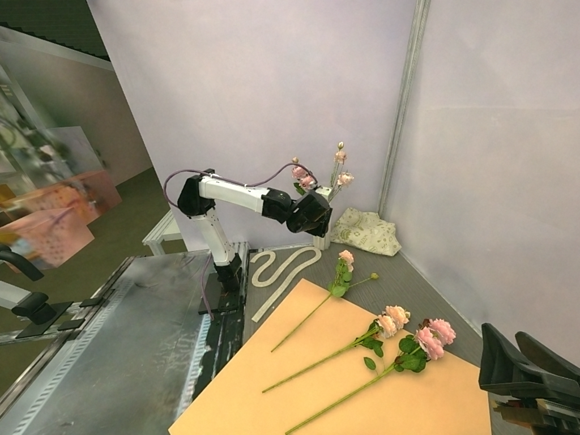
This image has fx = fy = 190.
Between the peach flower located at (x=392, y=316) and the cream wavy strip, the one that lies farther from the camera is the cream wavy strip.
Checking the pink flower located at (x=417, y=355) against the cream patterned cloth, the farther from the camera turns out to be the cream patterned cloth.
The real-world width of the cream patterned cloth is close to 0.287m.
